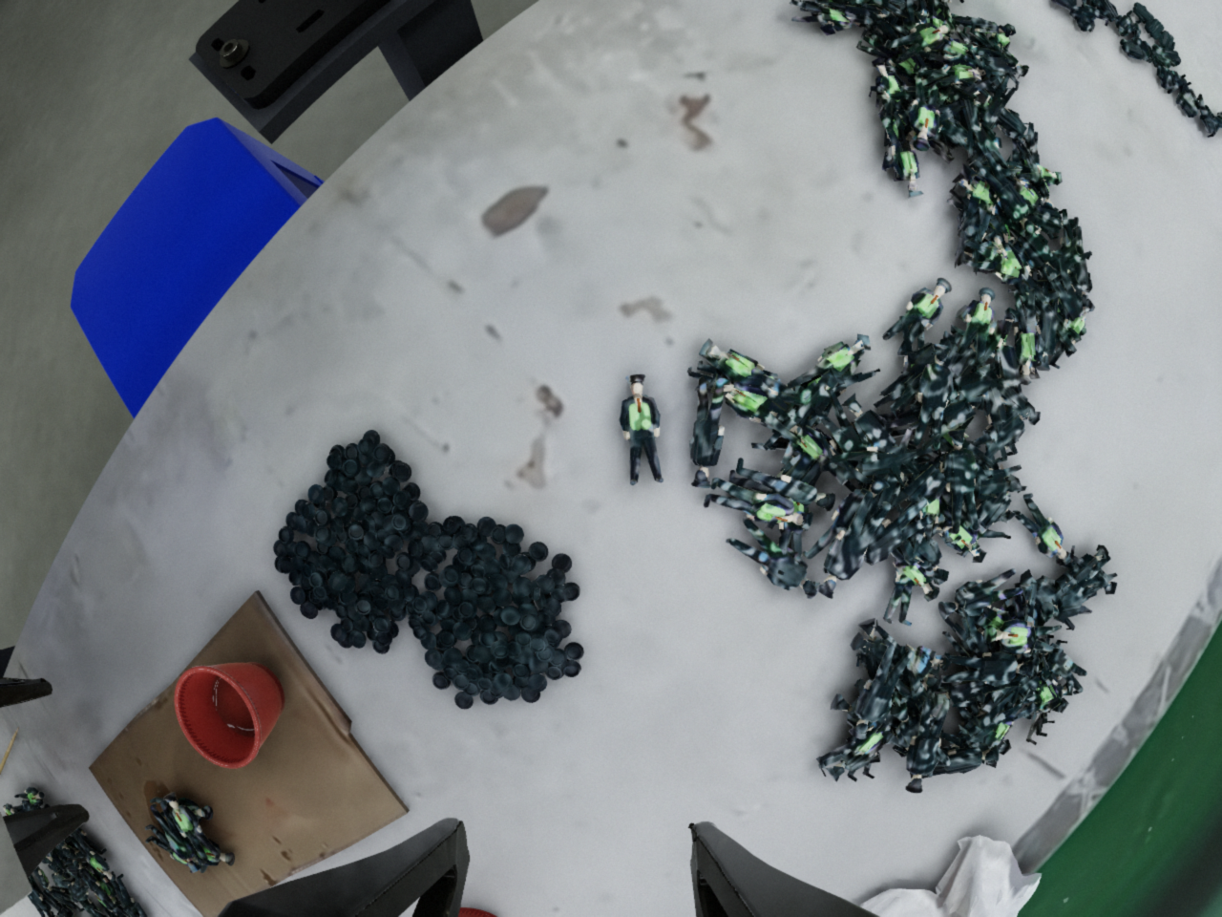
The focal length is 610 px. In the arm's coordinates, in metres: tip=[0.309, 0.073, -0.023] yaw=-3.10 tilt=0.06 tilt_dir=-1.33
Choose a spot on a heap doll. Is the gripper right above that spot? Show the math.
Heap doll: pixel (974, 600)
Spot straight below the gripper: (590, 729)
Offset right in the image ≈ 0.140 m
Offset up in the image ≈ 0.043 m
Image right, in the arm's axes = (cos(yaw), sin(yaw)) = (cos(-3.10), sin(-3.10)) = (-0.999, -0.042)
Image up, in the arm's axes = (-sin(yaw), cos(yaw)) = (0.042, -0.999)
Move = offset right × image right + offset up × image up = 0.140 × (-0.999, -0.042) + 0.043 × (0.042, -0.999) = (-0.138, -0.049) m
New position = tip + move = (0.309, 0.073) + (-0.138, -0.049) = (0.171, 0.024) m
Distance to move = √((-0.138)² + (-0.049)²) = 0.146 m
Lined up (within 0.02 m)? 0.146 ≥ 0.02, so no
